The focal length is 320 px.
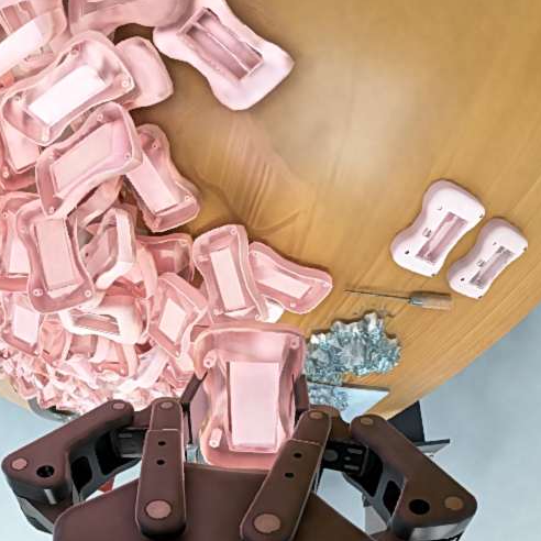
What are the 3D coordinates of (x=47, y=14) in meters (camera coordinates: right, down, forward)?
(-0.115, -0.136, 0.098)

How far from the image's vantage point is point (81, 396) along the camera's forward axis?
484mm

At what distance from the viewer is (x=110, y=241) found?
8.17 inches

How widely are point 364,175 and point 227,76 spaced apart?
0.121 meters

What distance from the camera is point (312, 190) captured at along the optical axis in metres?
0.236

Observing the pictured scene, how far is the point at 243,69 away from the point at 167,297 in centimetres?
19.6

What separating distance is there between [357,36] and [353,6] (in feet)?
0.069

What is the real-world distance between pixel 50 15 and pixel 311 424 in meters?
0.232

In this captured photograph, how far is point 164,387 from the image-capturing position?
434 mm

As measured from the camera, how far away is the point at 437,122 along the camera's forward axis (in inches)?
7.33

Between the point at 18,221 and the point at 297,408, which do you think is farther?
the point at 18,221

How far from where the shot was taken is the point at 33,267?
18.9cm

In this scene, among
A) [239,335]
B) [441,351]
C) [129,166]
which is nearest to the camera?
[239,335]

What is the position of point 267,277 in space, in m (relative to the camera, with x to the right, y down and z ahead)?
(-0.002, 0.006, 0.283)

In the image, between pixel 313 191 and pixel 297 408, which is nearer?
pixel 297 408

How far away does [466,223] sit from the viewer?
0.221 meters

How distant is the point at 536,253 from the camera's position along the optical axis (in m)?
0.249

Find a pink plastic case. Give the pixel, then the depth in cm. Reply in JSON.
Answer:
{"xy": [442, 228], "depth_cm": 23.6}
